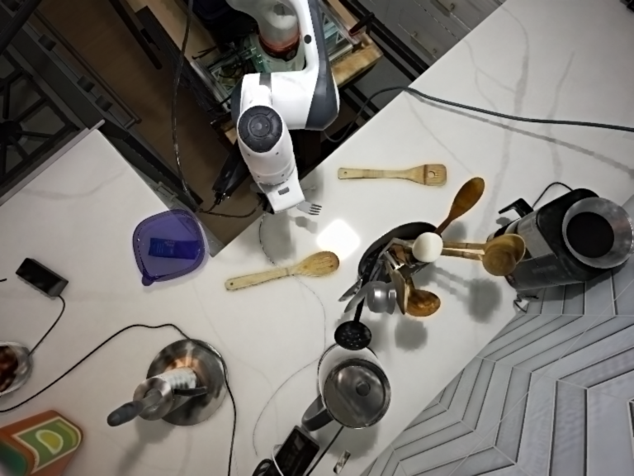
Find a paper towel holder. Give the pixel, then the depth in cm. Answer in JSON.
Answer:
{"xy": [178, 352], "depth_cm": 95.8}

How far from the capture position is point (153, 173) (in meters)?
1.47

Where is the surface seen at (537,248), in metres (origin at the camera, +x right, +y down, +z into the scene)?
(0.455, 0.021, 0.798)

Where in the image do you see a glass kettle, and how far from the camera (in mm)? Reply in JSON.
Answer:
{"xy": [357, 373], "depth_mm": 730}

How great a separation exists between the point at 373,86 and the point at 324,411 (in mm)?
1809

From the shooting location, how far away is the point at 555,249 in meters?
0.75

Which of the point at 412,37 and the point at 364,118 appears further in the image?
the point at 364,118

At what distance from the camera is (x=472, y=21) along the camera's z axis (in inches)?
61.96

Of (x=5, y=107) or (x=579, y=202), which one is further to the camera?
(x=5, y=107)

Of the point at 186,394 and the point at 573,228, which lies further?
the point at 186,394

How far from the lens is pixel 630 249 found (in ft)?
2.38

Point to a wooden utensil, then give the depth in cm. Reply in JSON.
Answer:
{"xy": [471, 190], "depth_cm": 80.3}

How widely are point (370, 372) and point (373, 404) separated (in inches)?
2.26

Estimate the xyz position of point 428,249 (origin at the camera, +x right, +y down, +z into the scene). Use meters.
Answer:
(0.247, 0.025, 0.858)

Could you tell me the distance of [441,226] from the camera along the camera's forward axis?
86.5 centimetres

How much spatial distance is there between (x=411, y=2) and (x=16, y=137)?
1.65 metres

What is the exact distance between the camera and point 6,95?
107.5 cm

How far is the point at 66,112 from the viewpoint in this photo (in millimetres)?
1103

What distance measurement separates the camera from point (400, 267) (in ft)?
2.78

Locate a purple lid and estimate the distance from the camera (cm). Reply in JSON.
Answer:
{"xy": [166, 248], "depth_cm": 96.5}

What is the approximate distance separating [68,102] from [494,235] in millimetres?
1222
